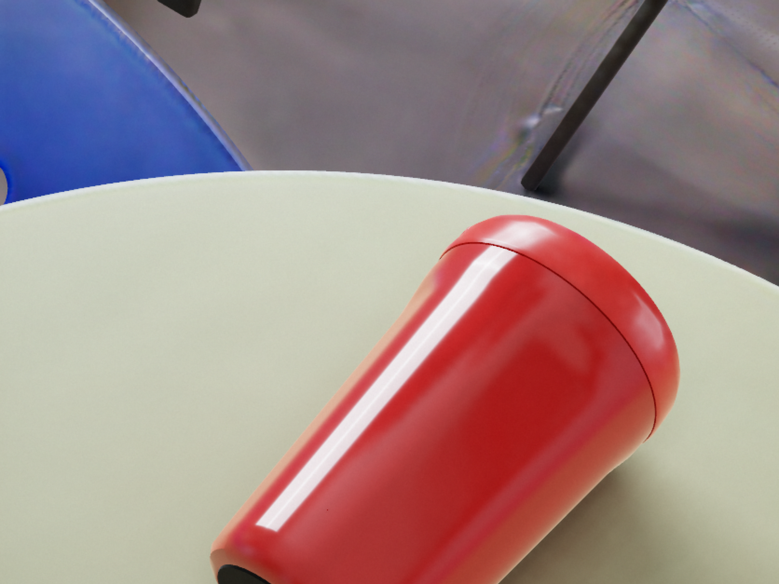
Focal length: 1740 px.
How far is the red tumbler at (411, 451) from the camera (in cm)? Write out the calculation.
Actual size ~ 7.3 cm
Edge pixels: (336, 391), (532, 548)
Size in pixels = sqrt((532 - 336)**2 + (548 - 391)**2) = 251 px
Depth = focal length * actual size / size in pixels = 1740 * 7.3 / 251 = 50.6 cm
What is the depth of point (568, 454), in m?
0.501
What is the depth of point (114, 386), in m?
0.591
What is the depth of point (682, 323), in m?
0.618
